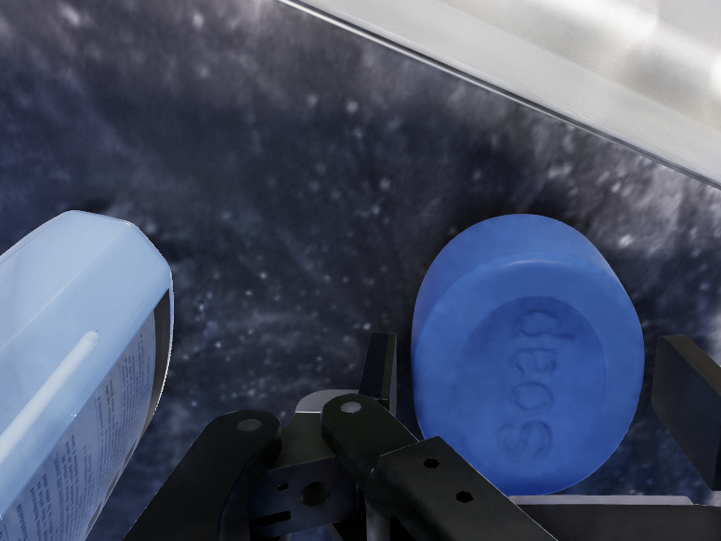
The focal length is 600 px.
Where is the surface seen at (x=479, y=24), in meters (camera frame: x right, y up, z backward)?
(0.045, 0.092, -0.223)

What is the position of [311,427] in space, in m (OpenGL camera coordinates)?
(-0.009, -0.031, -0.121)

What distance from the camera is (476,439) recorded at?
146mm

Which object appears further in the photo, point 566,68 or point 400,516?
point 566,68

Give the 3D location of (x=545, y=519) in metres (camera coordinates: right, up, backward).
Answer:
(0.028, -0.037, -0.088)

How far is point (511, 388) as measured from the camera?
14.2 cm

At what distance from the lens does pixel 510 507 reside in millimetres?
80

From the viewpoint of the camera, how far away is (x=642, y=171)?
142mm

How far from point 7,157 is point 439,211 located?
104mm

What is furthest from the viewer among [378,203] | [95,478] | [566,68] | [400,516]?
[566,68]

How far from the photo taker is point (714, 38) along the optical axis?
25.8 centimetres

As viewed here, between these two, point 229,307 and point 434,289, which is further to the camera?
point 229,307

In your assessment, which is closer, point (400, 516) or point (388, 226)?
point (400, 516)

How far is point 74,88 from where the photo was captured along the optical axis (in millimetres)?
145

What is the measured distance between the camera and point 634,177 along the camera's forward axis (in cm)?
14.3

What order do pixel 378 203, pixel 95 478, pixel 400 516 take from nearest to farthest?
1. pixel 400 516
2. pixel 95 478
3. pixel 378 203

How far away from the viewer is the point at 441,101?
13.9cm

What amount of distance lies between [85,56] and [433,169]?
8.2 centimetres

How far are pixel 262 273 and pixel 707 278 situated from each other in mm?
120

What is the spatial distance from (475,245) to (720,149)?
12.5 cm

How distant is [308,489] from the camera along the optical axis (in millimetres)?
118

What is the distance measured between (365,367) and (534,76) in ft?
0.33

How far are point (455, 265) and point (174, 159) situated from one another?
0.07 meters
